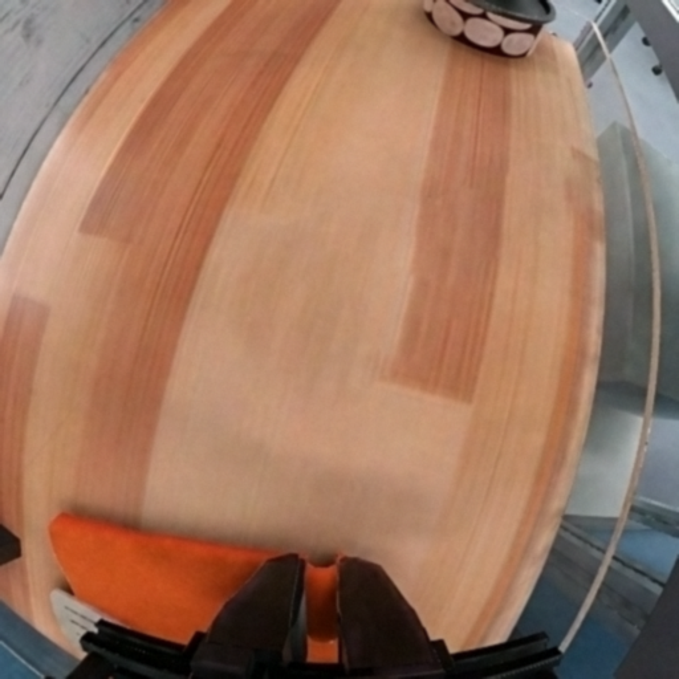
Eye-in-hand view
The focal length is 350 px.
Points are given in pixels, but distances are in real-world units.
[request] The spot at pixel (223, 564) and the spot at pixel (602, 604): distance?
[reply] 235 mm
[request] What is the depth value of the spot at pixel (602, 604)?
[reply] 132 mm
[request] I wonder if the spot at pixel (285, 584) is further away from the camera than the spot at pixel (670, 475). Write 1 for yes and 0 for no.
[reply] 0
